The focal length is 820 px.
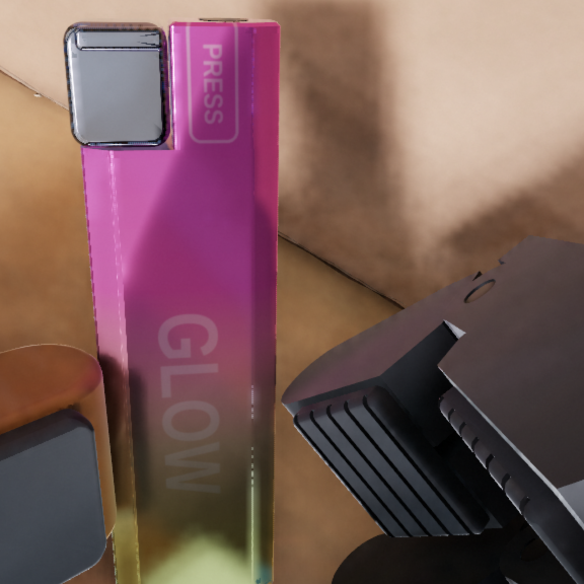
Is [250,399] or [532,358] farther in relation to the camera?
[250,399]

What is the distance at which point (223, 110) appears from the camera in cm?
9.3

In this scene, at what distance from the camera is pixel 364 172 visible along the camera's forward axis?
0.160m

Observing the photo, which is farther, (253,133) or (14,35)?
(14,35)

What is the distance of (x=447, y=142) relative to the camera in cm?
14.7

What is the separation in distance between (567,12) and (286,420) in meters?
0.092

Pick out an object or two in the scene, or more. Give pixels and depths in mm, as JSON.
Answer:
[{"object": "yellow pink lighter", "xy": [194, 293], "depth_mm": 101}]

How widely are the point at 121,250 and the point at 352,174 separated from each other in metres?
0.074

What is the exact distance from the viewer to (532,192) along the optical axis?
0.149 m

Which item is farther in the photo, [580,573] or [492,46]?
[492,46]

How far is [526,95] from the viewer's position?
0.134 m

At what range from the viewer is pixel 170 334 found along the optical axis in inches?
4.02

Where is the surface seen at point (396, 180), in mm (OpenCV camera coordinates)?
(20, -21, 159)

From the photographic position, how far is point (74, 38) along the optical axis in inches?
3.47

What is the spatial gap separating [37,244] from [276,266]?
0.076m

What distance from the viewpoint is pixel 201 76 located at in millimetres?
91

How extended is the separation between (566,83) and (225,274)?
0.219 ft

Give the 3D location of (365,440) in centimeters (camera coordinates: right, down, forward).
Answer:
(0.8, 1.7, 9.3)
